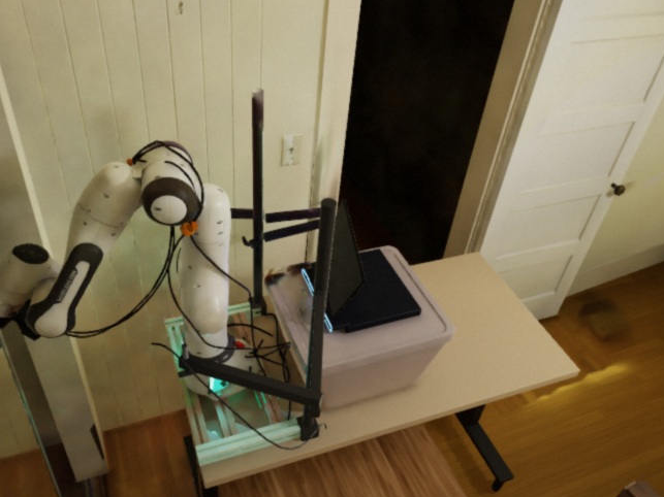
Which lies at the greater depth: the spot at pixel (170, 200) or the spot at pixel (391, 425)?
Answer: The spot at pixel (391, 425)
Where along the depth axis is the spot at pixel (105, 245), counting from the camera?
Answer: 1.25 meters
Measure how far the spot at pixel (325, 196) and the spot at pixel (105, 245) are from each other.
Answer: 1.00 meters
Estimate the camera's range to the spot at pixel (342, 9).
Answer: 1.72 meters
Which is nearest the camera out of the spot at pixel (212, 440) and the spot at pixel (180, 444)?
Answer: The spot at pixel (212, 440)
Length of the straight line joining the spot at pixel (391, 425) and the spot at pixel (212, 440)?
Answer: 0.49 meters
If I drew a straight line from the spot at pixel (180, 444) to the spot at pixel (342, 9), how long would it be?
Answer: 1.80 meters
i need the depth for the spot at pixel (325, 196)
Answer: 2.13 meters
